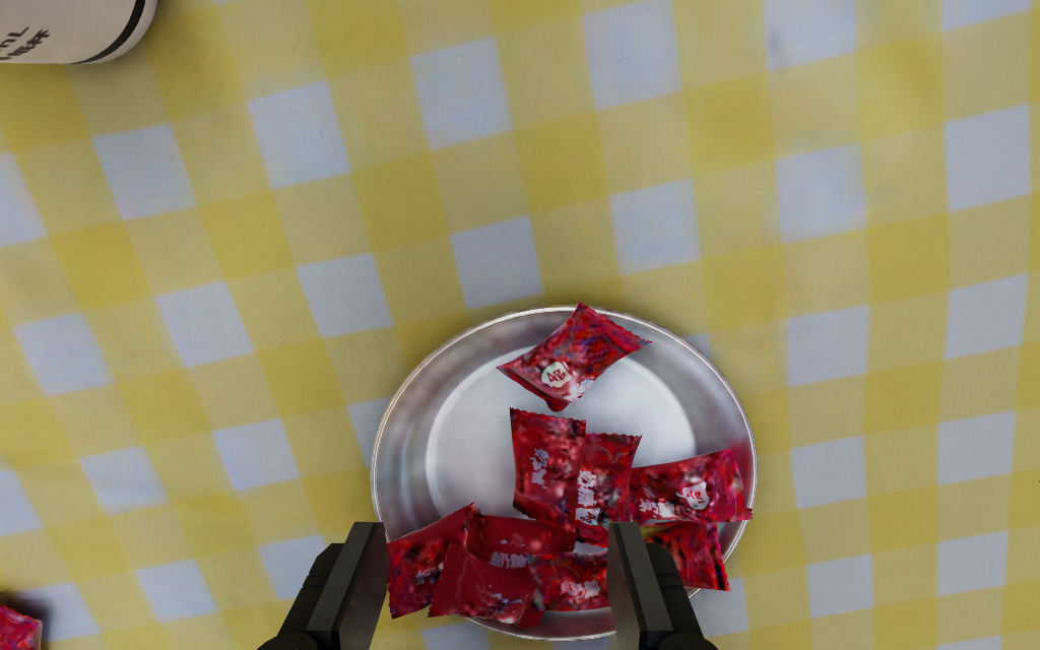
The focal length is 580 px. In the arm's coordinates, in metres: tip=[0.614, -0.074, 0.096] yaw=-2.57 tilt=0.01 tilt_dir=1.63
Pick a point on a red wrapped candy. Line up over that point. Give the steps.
Red wrapped candy: pixel (538, 466)
Spot straight below the gripper: (505, 425)
Offset right in the image ≈ 0.013 m
Offset up in the image ≈ -0.009 m
Image right, in the arm's axes = (cos(yaw), sin(yaw)) = (cos(-2.57), sin(-2.57)) = (-0.841, -0.541)
Image up, in the arm's axes = (-sin(yaw), cos(yaw)) = (0.541, -0.841)
Move = offset right × image right + offset up × image up = 0.013 × (-0.841, -0.541) + (-0.009) × (0.541, -0.841) = (-0.016, 0.001) m
New position = tip + move = (0.614, -0.074) + (-0.016, 0.001) = (0.598, -0.073) m
Length of the move = √((-0.016)² + 0.001²) = 0.016 m
Already lined up (within 0.02 m)? 0.016 < 0.02, so yes
